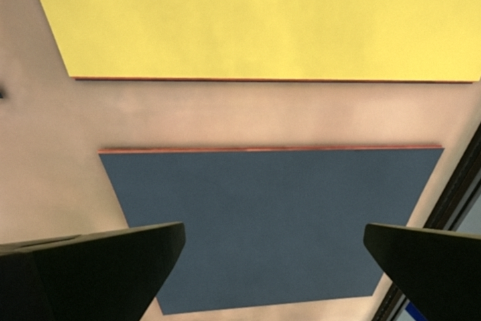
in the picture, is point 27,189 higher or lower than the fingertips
Higher
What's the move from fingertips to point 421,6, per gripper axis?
Right by 102 millimeters, up by 127 millimeters, forward by 74 millimeters
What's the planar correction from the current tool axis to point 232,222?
Left by 34 millimeters, down by 44 millimeters
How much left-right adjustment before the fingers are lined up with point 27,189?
Left by 208 millimeters
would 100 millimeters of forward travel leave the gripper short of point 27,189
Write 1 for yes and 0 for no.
0
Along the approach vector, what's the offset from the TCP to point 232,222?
100 millimeters
